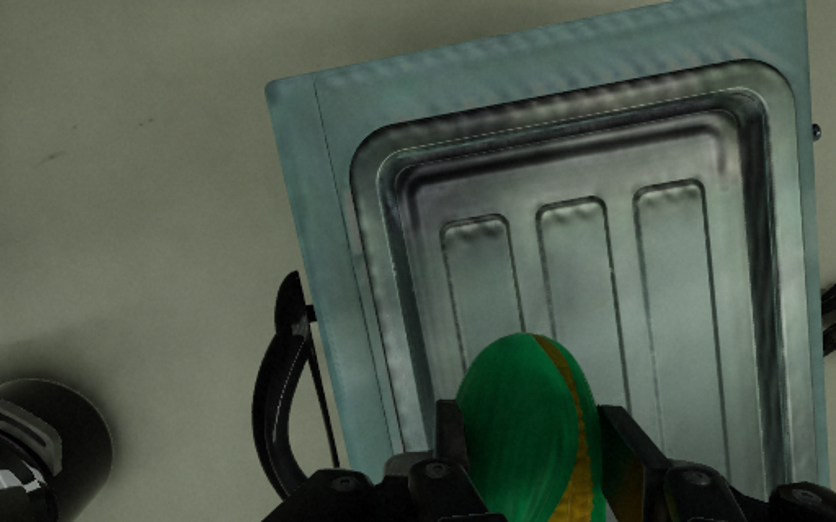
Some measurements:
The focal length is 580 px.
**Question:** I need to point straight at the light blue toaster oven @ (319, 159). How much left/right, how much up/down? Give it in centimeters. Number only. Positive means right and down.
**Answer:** [-6.4, -7.7]

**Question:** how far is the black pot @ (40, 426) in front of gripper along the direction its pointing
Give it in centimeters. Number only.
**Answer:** 17.0

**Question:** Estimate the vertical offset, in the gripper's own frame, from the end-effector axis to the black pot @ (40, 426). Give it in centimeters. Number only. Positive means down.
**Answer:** 7.9

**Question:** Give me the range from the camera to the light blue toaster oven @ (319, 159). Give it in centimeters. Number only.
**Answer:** 19.8

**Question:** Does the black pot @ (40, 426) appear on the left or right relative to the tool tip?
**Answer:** left

